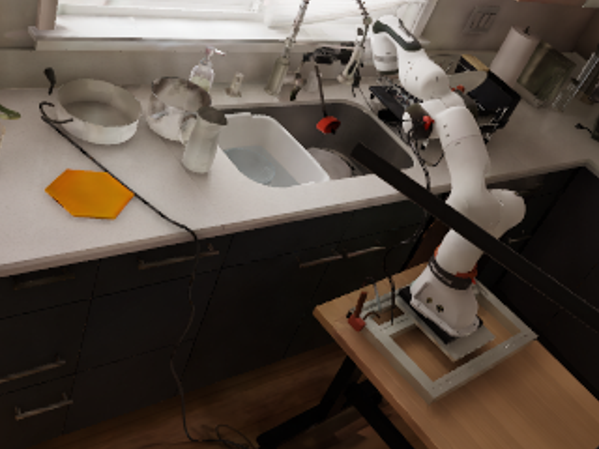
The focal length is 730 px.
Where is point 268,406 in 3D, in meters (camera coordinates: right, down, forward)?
(-0.111, 0.665, 2.642)

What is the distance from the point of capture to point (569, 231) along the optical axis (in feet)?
10.306

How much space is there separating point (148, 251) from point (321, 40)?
3.561 ft

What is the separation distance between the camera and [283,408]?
265.7 centimetres

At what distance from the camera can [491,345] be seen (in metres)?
2.158

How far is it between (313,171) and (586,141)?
1.425 metres

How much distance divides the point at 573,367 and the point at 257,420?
158.5cm

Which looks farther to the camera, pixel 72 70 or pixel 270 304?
pixel 270 304

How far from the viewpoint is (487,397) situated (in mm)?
1986

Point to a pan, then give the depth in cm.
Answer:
(94, 113), 206.4 cm

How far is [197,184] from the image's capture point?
1980 mm

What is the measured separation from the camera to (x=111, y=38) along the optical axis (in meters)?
2.064

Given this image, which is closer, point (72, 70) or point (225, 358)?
point (72, 70)

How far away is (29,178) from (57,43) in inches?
17.43

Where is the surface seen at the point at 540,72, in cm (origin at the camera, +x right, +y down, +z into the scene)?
(104.1, -65.7, 317.0)

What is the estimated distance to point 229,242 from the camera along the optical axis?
1992 mm

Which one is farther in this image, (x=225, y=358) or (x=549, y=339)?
(x=549, y=339)

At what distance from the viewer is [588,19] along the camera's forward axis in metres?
3.537

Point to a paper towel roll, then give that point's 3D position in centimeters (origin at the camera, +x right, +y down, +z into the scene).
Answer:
(515, 57), at (88.1, -67.9, 299.0)
